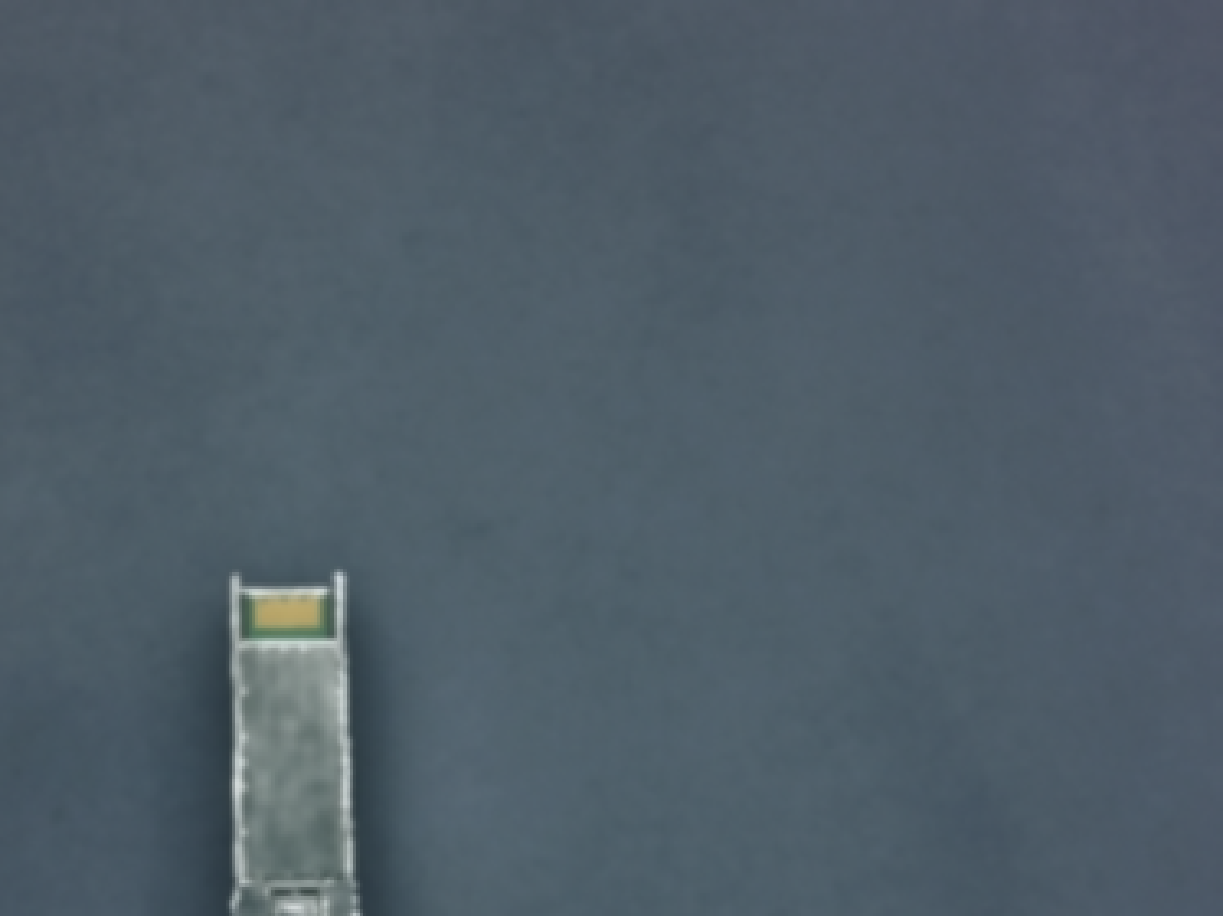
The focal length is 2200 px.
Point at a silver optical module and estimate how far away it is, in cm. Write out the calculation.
Position in the image: (286, 829)
Opposite edges: (232, 810), (349, 809)
Size in pixels = √((349 - 232)² + (810 - 809)²) = 117 px
True size ≈ 1.3 cm
Depth = focal length × true size / size in pixels = 2200 × 1.3 / 117 = 24.4 cm
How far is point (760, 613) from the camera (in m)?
0.280
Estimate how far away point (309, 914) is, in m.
0.248
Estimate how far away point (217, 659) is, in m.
0.271
